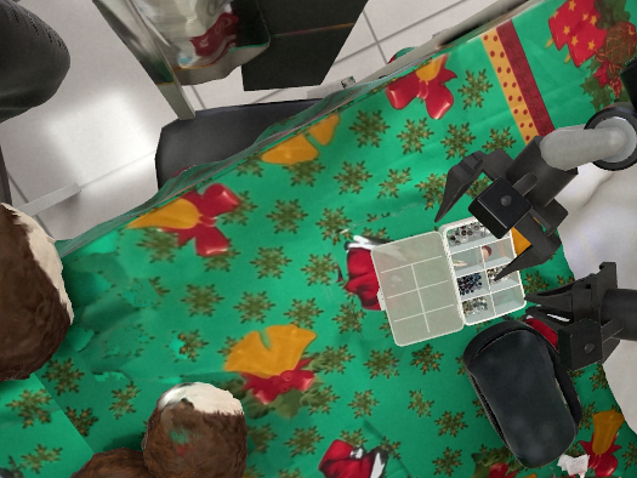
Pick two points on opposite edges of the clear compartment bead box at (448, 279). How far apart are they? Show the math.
Real size ≈ 13.6 cm
Opposite edges: (434, 230), (462, 327)
Apparent size = √((462 − 434)² + (327 − 230)²) = 101 px
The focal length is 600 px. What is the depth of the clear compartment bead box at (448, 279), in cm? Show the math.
Depth = focal length × real size / apparent size = 600 × 13.6 / 101 = 80.8 cm
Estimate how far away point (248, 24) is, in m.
0.68
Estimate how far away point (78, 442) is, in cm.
71.4
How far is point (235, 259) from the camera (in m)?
0.72
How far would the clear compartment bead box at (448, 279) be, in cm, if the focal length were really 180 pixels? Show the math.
Depth = focal length × real size / apparent size = 180 × 13.6 / 101 = 24.2 cm
